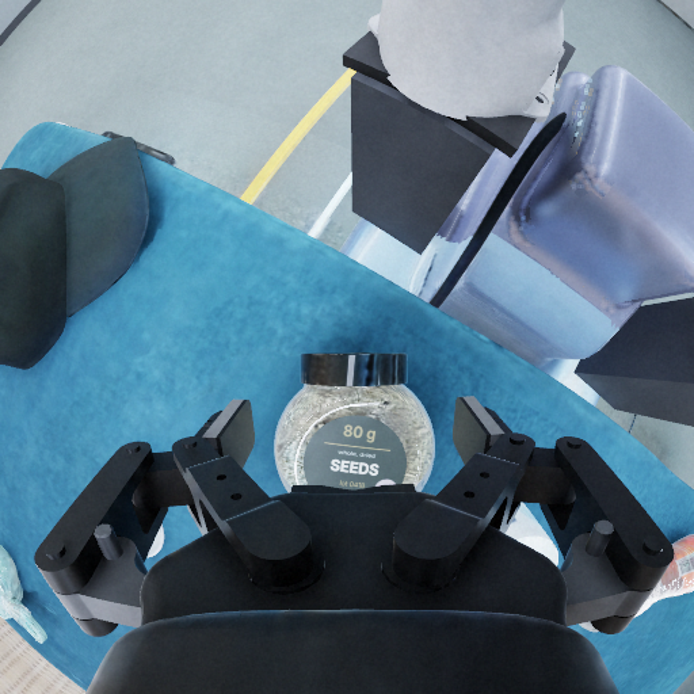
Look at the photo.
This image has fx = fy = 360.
the spot at (x=689, y=414) z distance from camera - 342 mm.
the spot at (x=523, y=77) to the spot at (x=689, y=414) straight line - 495 mm.
3D distance between the spot at (x=411, y=214) and the spot at (x=357, y=44) - 250 mm.
distance from camera to the spot at (x=552, y=557) - 166 mm.
the spot at (x=552, y=557) distance from the spot at (x=399, y=168) - 388 mm.
range to the spot at (x=22, y=361) - 230 mm.
proximity winner the spot at (x=411, y=214) vs the spot at (x=523, y=77) - The spot at (x=523, y=77).
